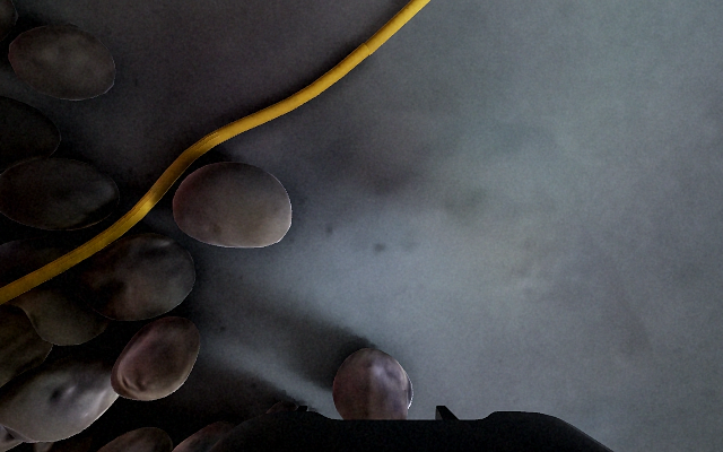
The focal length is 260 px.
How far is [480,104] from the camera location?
13.0 centimetres

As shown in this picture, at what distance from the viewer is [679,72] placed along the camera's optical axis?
129mm

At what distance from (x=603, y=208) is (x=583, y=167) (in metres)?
0.025

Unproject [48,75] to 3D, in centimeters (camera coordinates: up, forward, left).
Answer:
(6.1, 10.4, 12.6)

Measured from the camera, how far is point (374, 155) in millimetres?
133

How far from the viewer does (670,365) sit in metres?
0.150

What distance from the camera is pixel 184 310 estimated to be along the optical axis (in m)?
0.143

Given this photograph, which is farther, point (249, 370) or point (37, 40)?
point (249, 370)

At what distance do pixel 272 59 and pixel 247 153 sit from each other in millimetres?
47

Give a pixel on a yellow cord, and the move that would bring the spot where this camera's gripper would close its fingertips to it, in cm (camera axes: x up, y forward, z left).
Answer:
(334,76), offset (15.9, 0.3, 1.8)

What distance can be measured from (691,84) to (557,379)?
169mm

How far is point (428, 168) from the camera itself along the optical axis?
0.441 feet

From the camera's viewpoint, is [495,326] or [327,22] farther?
[495,326]

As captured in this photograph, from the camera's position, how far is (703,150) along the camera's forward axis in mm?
134

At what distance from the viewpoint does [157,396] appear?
11.7cm

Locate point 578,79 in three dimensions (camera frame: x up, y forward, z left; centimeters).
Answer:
(7.3, 12.9, -10.8)

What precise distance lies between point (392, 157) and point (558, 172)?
0.285ft
